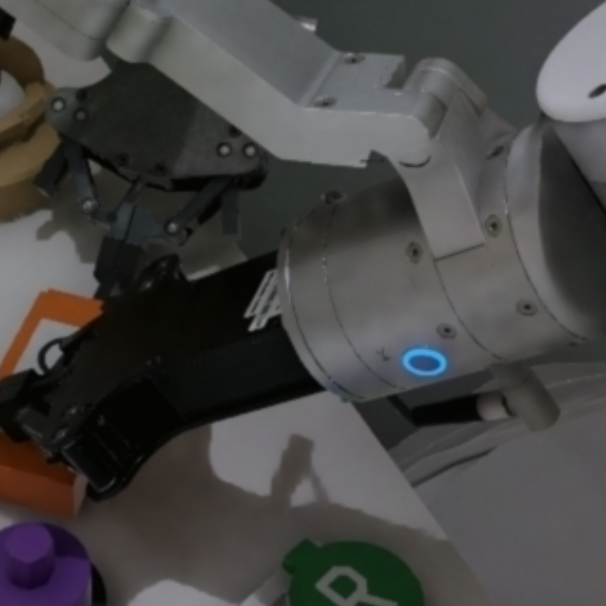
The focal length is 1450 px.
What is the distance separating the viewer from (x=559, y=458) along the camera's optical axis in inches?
44.64

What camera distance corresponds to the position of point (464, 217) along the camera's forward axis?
1.170ft

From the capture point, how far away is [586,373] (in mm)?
1515

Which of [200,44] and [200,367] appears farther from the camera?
[200,367]

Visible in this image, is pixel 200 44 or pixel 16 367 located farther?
pixel 16 367

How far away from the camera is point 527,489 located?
1.109 m

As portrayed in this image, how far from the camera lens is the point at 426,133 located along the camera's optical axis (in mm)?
351

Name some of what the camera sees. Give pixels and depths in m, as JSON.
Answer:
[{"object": "purple cylinder", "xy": [31, 595], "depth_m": 0.449}]

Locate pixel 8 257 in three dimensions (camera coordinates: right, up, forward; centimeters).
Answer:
(-12.1, 1.9, 59.0)

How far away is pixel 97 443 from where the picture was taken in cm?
44.1

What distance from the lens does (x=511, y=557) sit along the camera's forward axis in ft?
3.485

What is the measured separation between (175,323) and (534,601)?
0.663 meters

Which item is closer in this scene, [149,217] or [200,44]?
[200,44]

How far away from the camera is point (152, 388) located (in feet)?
1.527

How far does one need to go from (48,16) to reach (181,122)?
0.706 ft

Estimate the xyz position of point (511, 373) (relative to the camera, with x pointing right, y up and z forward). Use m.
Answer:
(0.058, -0.020, 0.409)

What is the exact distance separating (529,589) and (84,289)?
0.566 meters

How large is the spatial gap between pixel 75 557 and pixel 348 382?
12.2 cm
